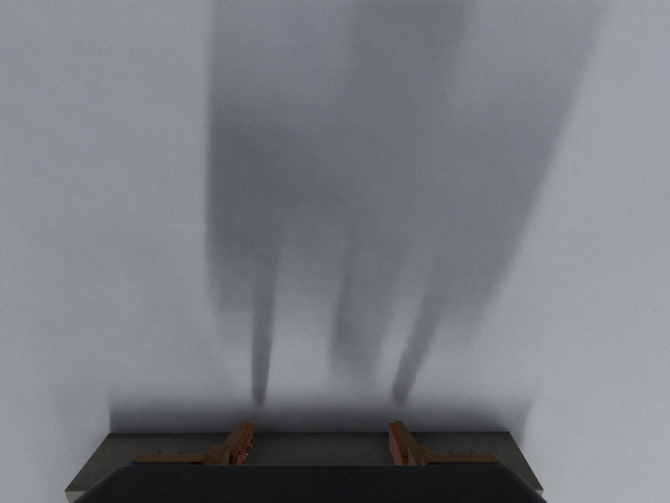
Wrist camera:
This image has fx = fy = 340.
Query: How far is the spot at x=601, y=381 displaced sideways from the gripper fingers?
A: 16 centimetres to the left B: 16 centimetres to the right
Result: B
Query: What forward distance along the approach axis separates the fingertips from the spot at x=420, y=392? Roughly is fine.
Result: 1 centimetre
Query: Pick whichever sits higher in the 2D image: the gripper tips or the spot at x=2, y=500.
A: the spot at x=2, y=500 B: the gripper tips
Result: B
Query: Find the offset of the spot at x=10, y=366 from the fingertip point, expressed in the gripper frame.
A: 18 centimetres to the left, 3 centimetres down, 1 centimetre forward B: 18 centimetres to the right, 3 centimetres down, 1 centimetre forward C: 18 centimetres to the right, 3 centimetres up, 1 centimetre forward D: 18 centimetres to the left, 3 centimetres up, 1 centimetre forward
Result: D
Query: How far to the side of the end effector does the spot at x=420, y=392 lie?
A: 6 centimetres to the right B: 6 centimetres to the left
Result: A
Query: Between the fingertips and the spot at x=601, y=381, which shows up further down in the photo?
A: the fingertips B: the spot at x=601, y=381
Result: A
